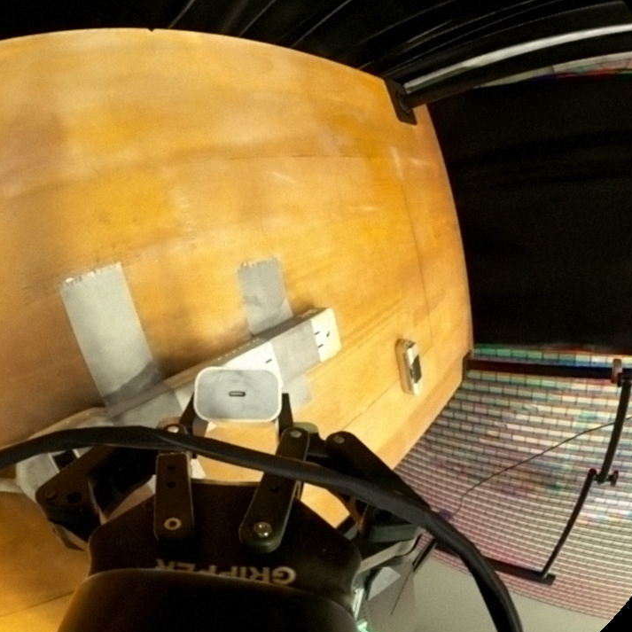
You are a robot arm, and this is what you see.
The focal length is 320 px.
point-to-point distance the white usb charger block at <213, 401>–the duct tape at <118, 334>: 0.103 m.
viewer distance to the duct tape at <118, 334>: 0.191 m.
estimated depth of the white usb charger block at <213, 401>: 0.143 m.
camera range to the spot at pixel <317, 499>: 0.338 m.
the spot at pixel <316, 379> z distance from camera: 0.327 m.
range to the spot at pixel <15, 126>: 0.121 m.
